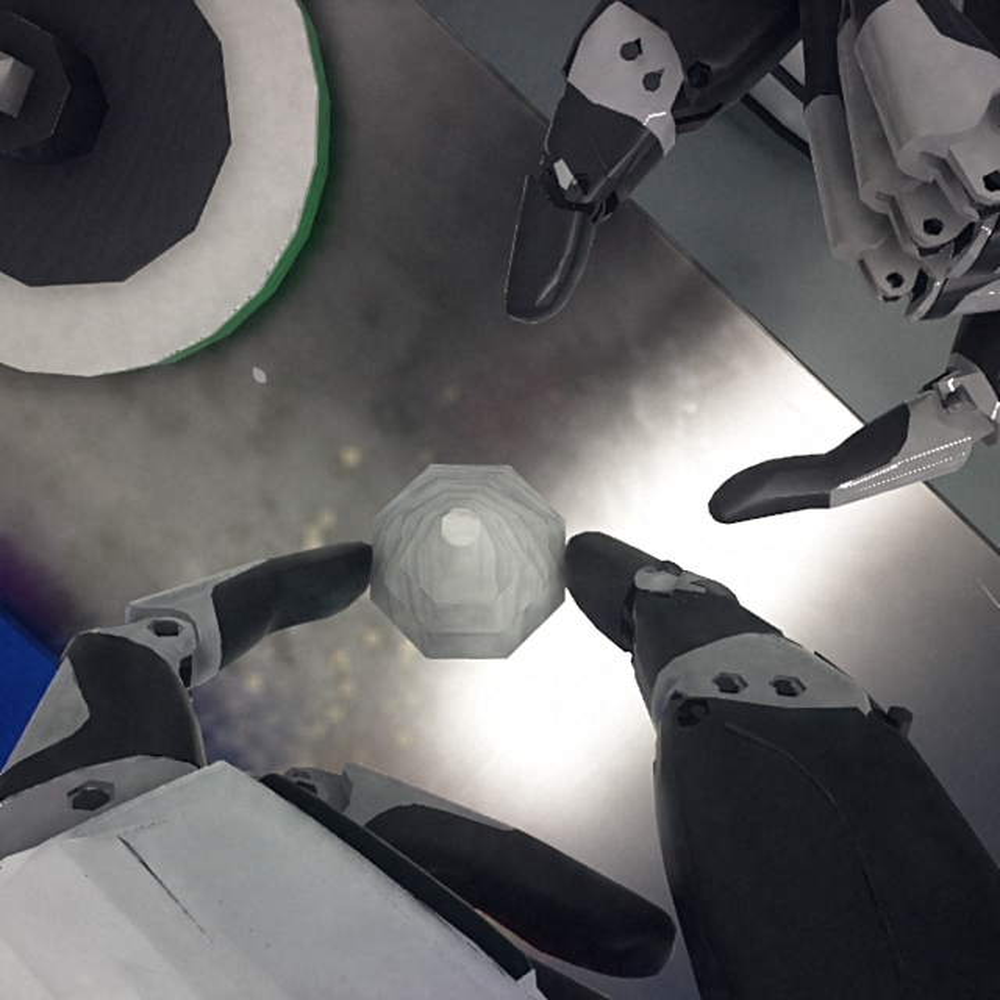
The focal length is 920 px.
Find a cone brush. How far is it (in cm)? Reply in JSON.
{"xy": [449, 575], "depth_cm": 12.4}
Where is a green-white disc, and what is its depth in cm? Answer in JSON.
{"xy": [177, 292], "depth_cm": 25.0}
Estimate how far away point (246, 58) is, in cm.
23.8
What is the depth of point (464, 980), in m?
0.065
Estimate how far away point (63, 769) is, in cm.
8.7
